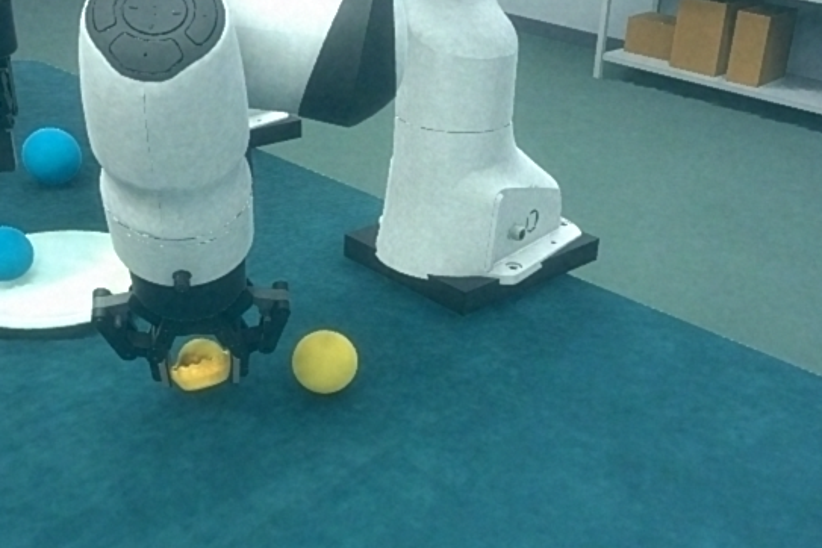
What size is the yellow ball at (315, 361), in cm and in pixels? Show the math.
Real size ≈ 4.9 cm
Endpoints: (292, 361), (356, 361)
Size in the image = 356 − 292 = 64 px
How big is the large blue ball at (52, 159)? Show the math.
Real size ≈ 6.1 cm
Endpoints: (52, 129), (52, 184)
Size in the image = 184 − 129 = 55 px
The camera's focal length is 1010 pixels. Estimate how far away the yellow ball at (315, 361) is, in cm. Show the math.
Depth = focal length × real size ÷ size in the image = 1010 × 4.9 ÷ 64 = 77.3 cm
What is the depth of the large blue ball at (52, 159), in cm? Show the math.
Depth = focal length × real size ÷ size in the image = 1010 × 6.1 ÷ 55 = 112.0 cm
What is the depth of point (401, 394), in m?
0.814
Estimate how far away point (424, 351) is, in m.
0.877
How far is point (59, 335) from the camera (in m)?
0.858
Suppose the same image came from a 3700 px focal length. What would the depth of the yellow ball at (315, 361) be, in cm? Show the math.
Depth = focal length × real size ÷ size in the image = 3700 × 4.9 ÷ 64 = 283.3 cm
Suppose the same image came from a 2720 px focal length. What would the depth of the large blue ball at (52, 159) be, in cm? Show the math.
Depth = focal length × real size ÷ size in the image = 2720 × 6.1 ÷ 55 = 301.7 cm
